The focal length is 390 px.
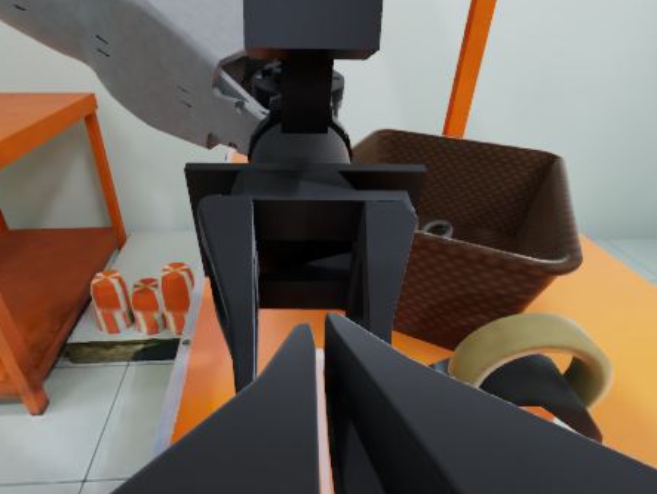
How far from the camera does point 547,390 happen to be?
0.286m

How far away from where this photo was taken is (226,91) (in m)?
0.238

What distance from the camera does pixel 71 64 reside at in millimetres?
1488

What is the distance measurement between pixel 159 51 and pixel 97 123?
5.408 ft

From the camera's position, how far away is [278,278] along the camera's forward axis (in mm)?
176

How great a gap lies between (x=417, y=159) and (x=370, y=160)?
0.277ft

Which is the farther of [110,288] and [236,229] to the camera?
[110,288]

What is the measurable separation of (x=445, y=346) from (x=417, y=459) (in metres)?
0.414

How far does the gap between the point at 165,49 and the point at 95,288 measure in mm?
1221

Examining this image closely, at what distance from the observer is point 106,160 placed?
1.649 meters

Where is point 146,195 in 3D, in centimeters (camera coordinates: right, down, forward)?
(-90.5, -25.3, 182.2)

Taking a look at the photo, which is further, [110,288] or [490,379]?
[110,288]

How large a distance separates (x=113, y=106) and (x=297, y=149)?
69.89 inches

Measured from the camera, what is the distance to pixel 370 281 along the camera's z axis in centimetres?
13.2

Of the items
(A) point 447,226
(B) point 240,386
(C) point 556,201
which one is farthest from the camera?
(A) point 447,226

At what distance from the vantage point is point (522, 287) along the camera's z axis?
0.349 metres

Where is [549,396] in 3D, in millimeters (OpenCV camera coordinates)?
(148, 102, 281)

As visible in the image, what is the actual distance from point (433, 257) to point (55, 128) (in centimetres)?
139.6

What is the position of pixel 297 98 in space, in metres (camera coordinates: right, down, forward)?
(-0.014, -0.060, 0.156)

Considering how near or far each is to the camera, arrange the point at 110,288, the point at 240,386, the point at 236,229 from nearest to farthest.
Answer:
the point at 240,386
the point at 236,229
the point at 110,288

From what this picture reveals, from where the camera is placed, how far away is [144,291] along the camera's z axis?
1.254 m

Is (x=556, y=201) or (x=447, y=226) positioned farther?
(x=447, y=226)

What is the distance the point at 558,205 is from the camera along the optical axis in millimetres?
442
